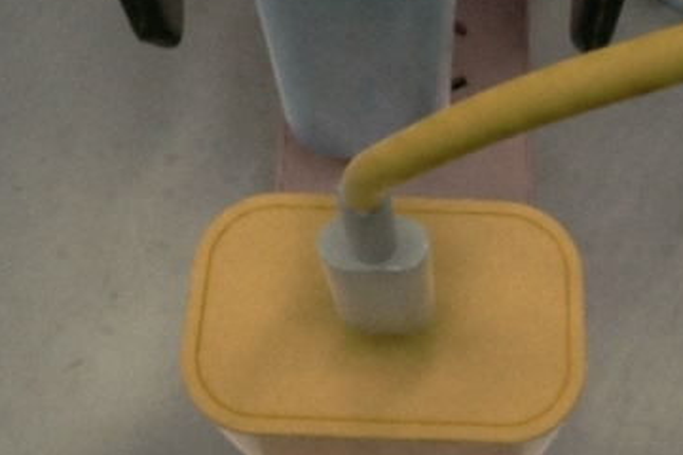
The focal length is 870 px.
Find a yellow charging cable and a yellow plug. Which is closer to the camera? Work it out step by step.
Yellow charging cable: at (505, 118), depth: about 5.3 cm
Yellow plug: at (503, 270), depth: about 9.6 cm
Comparison: 5.3 < 9.6
Answer: yellow charging cable
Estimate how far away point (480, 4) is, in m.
0.160
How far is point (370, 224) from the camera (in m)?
0.070
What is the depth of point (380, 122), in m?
0.137
